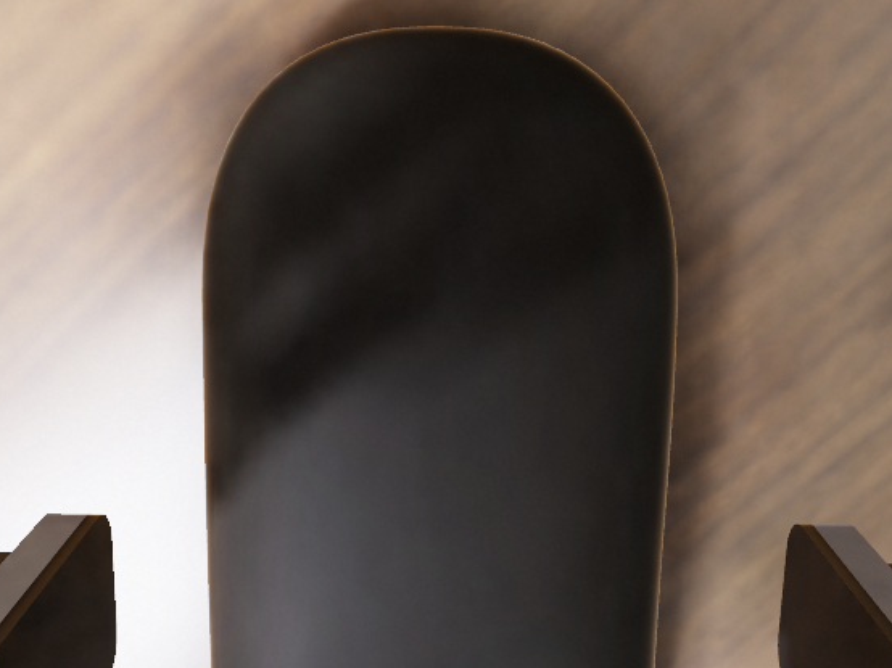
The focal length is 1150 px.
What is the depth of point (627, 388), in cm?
16.0
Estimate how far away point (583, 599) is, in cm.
16.5
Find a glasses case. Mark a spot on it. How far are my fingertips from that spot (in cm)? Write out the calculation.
Where the fingertips would meet: pixel (450, 569), depth: about 15.2 cm
Glasses case: pixel (351, 263), depth: about 15.5 cm
Forward = object depth - fingertip depth = 15.5 - 15.2 = 0.3 cm
Right of the fingertips: about -1.3 cm
Down from the fingertips: about -4.1 cm
Distance = sqrt(forward^2 + right^2 + down^2) = sqrt(0.3^2 + (-1.3)^2 + (-4.1)^2) = 4.3 cm
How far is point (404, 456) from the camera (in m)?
0.16
